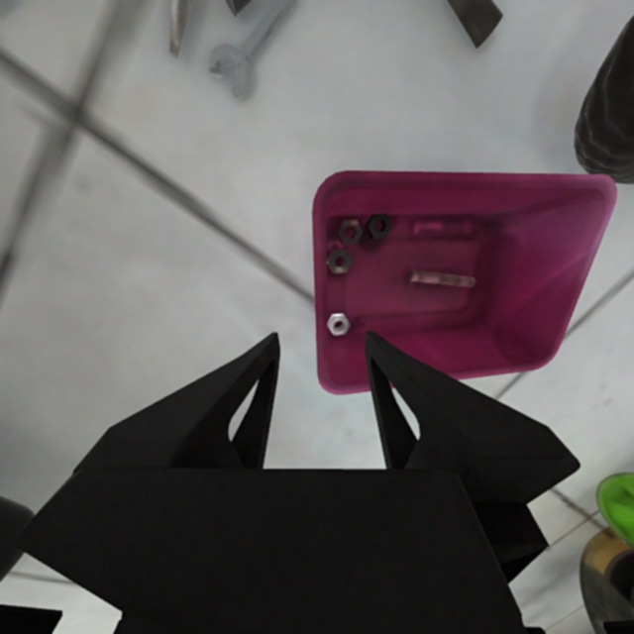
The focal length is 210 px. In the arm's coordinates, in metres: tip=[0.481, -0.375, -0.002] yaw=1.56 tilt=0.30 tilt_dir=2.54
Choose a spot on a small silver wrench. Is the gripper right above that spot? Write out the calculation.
Small silver wrench: at (256, 39)
Spot straight below the gripper: (318, 330)
Offset right in the image ≈ -0.024 m
Offset up in the image ≈ 0.165 m
Image right, in the arm's axes = (cos(yaw), sin(yaw)) = (cos(1.56), sin(1.56)) = (0.011, 1.000)
Image up, in the arm's axes = (-sin(yaw), cos(yaw)) = (-1.000, 0.011)
Move = offset right × image right + offset up × image up = -0.024 × (0.011, 1.000) + 0.165 × (-1.000, 0.011) = (-0.165, -0.022) m
Goal = tip + move = (0.481, -0.375) + (-0.165, -0.022) = (0.316, -0.397) m
Length of the move = √((-0.165)² + (-0.022)²) = 0.166 m
Lined up (within 0.02 m)? 0.166 ≥ 0.02, so no
